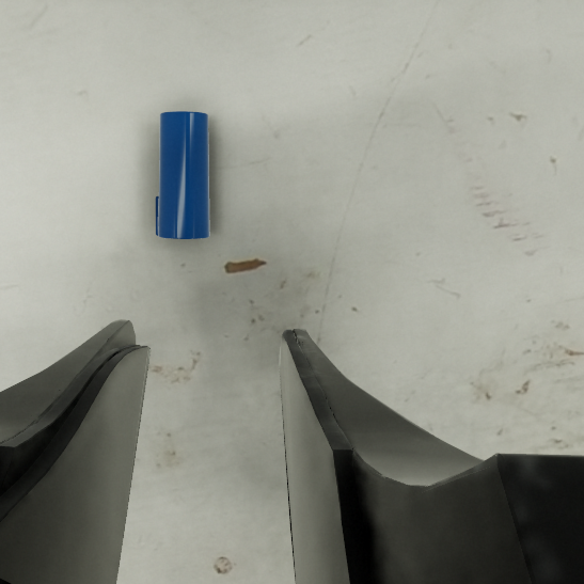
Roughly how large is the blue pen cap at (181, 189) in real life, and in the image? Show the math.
Physical size ≈ 3.5 cm
Endpoints: (181, 111), (182, 239)
Size in the image = √((182 − 181)² + (239 − 111)²) = 128 px
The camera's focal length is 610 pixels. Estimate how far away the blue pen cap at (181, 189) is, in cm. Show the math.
Distance from the camera = focal length × physical size / size in the image = 610 × 3.5 / 128 = 16.7 cm
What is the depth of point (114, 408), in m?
0.117
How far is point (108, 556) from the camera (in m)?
0.117
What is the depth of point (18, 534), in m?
0.070
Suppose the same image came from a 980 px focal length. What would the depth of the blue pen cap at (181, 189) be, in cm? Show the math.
Distance from the camera = focal length × physical size / size in the image = 980 × 3.5 / 128 = 26.8 cm
